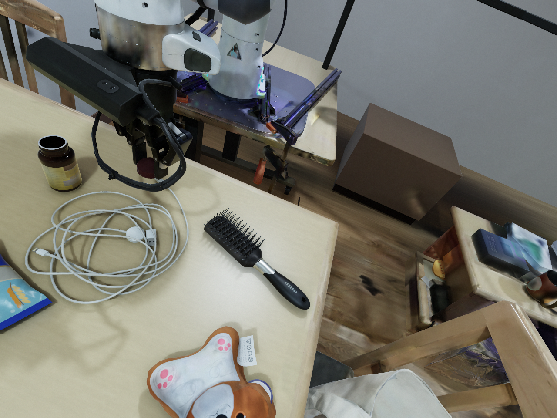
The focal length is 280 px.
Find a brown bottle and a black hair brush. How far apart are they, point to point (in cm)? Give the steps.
Brown bottle: pixel (64, 179), depth ≈ 45.8 cm
Black hair brush: pixel (232, 246), depth ≈ 47.6 cm
Gap across the image ≈ 29.0 cm
Depth gap = 47.6 − 45.8 = 1.8 cm
Distance = √(gap across the image² + depth gap²) = √(29.0² + 1.8²) = 29.1 cm
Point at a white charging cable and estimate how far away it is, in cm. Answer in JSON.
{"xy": [132, 283], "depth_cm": 39.3}
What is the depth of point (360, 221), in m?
1.827
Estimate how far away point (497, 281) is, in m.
1.126
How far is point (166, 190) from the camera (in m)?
0.543
